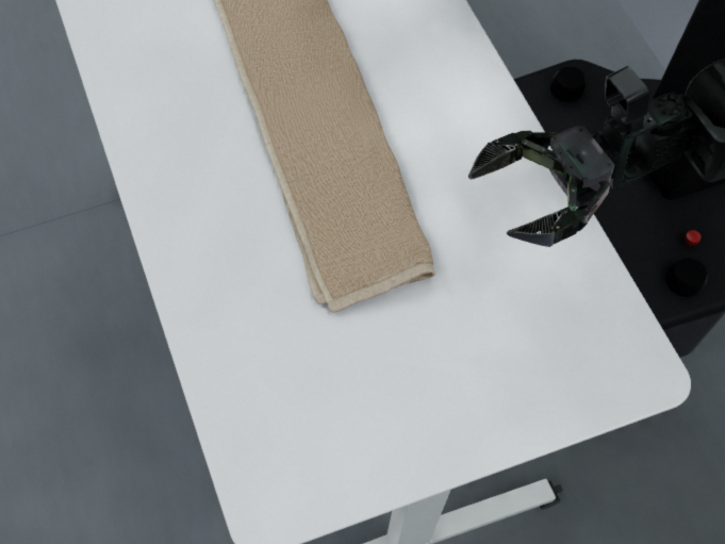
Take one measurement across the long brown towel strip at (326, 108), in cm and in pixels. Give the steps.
Actual size ≈ 16.7 cm
Edges: (261, 131), (369, 94)
Size in the image = √((369 − 261)² + (131 − 94)²) = 114 px
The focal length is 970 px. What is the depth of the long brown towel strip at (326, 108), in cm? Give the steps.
Distance from the camera = focal length × actual size ÷ size in the image = 970 × 16.7 ÷ 114 = 142.1 cm
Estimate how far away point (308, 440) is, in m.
1.205
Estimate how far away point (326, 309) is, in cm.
128.6
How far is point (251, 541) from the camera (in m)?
1.152
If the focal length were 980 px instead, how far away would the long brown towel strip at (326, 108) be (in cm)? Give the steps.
Distance from the camera = focal length × actual size ÷ size in the image = 980 × 16.7 ÷ 114 = 143.6 cm
